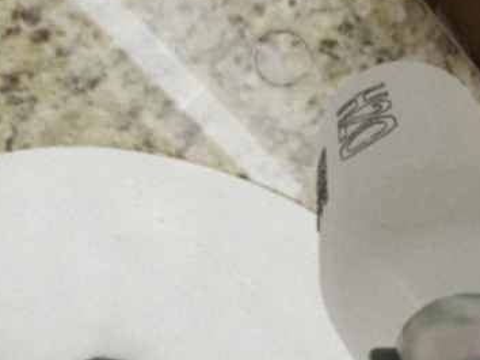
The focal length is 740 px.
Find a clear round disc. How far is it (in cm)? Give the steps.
Location: (282, 56)
Opposite edges: (260, 39), (302, 81)
Span in pixels = √((302 − 260)² + (81 − 39)²) = 59 px
Actual span ≈ 2.7 cm
Distance from the camera = focal length × actual span ÷ span in pixels = 740 × 2.7 ÷ 59 = 33.9 cm
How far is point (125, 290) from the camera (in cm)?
56.5
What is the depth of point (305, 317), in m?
0.55
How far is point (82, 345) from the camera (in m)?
0.59
